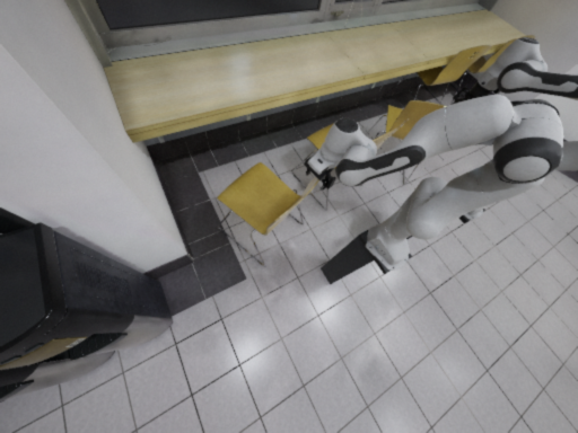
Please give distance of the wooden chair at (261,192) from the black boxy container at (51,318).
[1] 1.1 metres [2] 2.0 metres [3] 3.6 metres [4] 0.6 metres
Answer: [1] 1.1 metres
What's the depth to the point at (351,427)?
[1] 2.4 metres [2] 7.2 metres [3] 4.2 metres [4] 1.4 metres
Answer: [4] 1.4 metres
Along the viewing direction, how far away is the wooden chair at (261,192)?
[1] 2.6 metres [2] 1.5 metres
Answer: [2] 1.5 metres
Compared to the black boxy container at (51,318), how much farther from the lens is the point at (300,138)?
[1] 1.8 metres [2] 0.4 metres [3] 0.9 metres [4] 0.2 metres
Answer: [1] 1.8 metres
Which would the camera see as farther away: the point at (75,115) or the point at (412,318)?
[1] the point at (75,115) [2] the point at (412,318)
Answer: [2] the point at (412,318)
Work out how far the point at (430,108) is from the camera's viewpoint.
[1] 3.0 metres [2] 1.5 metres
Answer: [2] 1.5 metres
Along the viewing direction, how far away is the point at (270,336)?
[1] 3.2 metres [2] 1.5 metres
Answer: [2] 1.5 metres
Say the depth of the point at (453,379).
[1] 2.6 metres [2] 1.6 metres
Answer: [2] 1.6 metres
